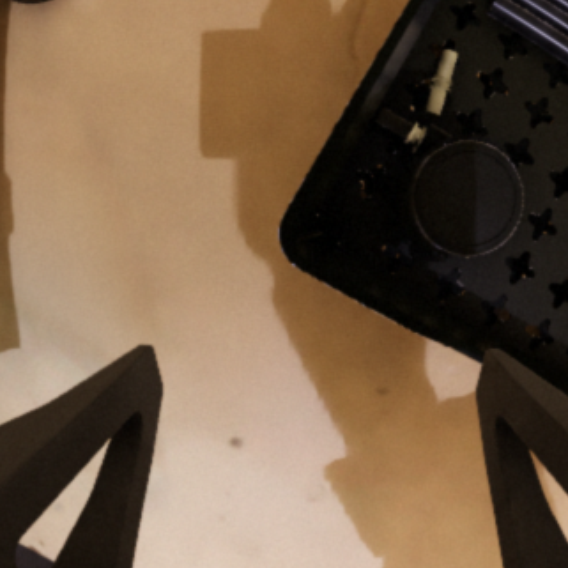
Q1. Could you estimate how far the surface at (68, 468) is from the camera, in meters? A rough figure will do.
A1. 0.07 meters

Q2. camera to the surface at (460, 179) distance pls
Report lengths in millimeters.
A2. 178 millimeters

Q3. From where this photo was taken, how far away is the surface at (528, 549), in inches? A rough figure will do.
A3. 3 inches

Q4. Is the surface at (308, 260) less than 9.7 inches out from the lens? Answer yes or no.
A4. Yes

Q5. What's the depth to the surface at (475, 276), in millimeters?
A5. 216 millimeters

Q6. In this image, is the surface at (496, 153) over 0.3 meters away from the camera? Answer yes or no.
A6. No

